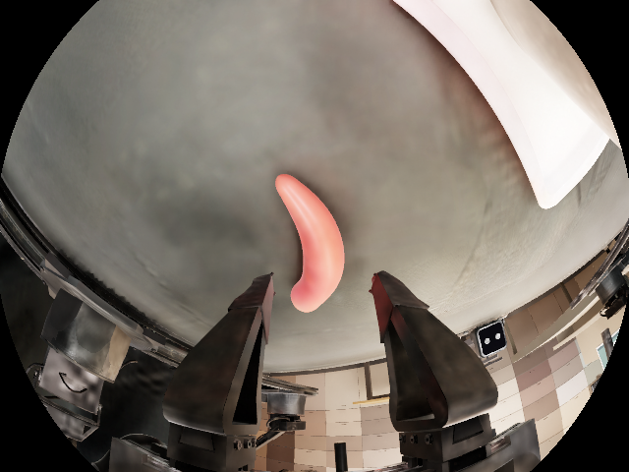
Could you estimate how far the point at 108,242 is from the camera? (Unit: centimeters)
~12.0 cm

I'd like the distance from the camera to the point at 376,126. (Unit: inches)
~3.0 in

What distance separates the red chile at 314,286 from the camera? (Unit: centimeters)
~11.5 cm

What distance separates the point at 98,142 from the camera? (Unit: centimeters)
~6.8 cm

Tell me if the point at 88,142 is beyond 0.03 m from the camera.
Yep

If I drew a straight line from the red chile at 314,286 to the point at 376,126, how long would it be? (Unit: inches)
~3.3 in

